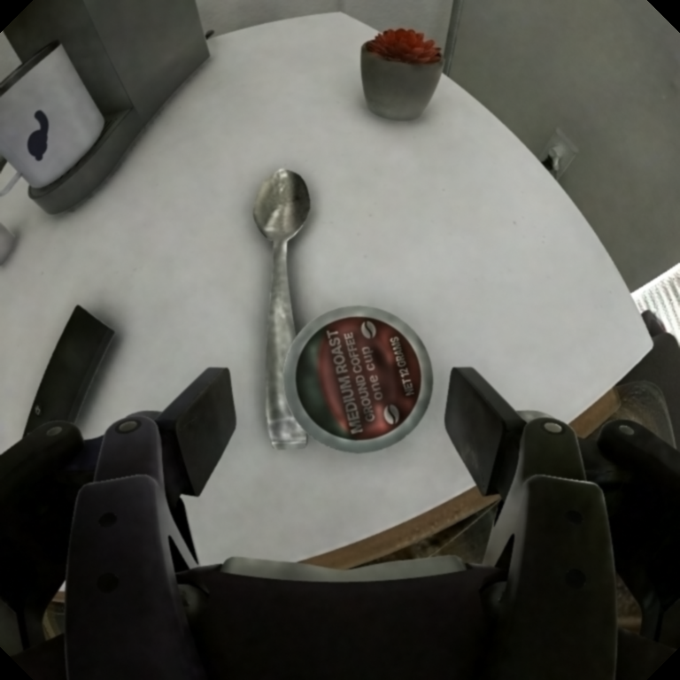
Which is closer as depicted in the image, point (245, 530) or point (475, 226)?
point (245, 530)

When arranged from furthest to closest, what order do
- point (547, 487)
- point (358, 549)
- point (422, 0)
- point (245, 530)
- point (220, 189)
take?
1. point (422, 0)
2. point (220, 189)
3. point (358, 549)
4. point (245, 530)
5. point (547, 487)

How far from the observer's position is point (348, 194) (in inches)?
6.99

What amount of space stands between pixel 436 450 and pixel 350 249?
112 millimetres

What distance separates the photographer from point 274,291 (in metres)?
0.148

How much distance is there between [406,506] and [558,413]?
95 millimetres

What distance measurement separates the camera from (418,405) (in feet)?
0.322

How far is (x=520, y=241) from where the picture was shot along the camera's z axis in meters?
0.169

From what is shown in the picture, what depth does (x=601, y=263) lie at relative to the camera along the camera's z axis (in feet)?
0.546

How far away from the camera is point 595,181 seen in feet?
1.374

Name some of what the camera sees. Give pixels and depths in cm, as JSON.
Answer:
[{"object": "succulent", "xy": [397, 74], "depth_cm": 15.6}, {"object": "white mug", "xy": [45, 143], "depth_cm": 12.4}, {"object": "silver spoon", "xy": [273, 219], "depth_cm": 17.0}, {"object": "black remote control", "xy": [78, 374], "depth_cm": 13.2}, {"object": "coffee pod", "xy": [377, 393], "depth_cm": 9.9}]

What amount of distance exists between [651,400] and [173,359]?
1.217 ft

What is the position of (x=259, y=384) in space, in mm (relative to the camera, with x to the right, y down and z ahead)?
(-38, 21, 145)

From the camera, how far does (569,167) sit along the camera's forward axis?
18.27 inches

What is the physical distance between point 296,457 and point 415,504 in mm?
59

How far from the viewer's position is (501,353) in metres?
0.149

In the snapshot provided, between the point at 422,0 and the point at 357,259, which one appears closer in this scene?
the point at 357,259

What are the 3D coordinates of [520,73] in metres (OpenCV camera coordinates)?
(0.394, -0.582, 0.433)
